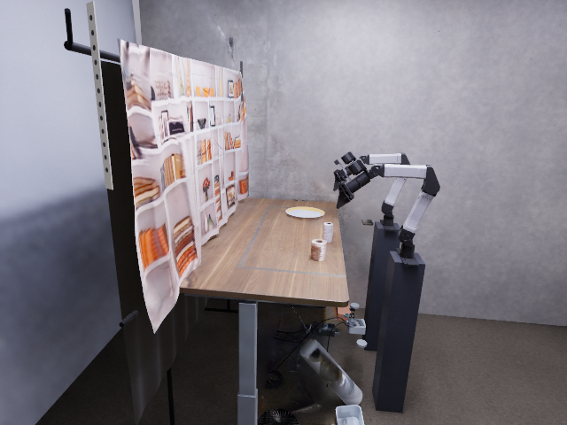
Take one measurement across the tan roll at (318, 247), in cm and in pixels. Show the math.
Real size ≈ 10.4 cm
Opposite edges: (318, 239), (318, 261)
Apparent size = 261 − 239 = 22 px
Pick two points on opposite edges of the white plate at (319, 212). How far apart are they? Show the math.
Real size ≈ 26.1 cm
Opposite edges: (286, 212), (325, 212)
Apparent size = 325 − 286 = 39 px
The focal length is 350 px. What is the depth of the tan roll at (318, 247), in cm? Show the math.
Depth = focal length × real size / apparent size = 350 × 10.4 / 22 = 165.5 cm
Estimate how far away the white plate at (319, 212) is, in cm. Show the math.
Depth = focal length × real size / apparent size = 350 × 26.1 / 39 = 234.2 cm
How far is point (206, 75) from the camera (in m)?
1.665
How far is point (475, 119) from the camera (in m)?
2.442
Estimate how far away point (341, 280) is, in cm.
146.5
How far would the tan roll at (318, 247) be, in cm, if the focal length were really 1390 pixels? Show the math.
Depth = focal length × real size / apparent size = 1390 × 10.4 / 22 = 657.1 cm
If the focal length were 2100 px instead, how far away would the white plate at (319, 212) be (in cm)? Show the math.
Depth = focal length × real size / apparent size = 2100 × 26.1 / 39 = 1405.4 cm
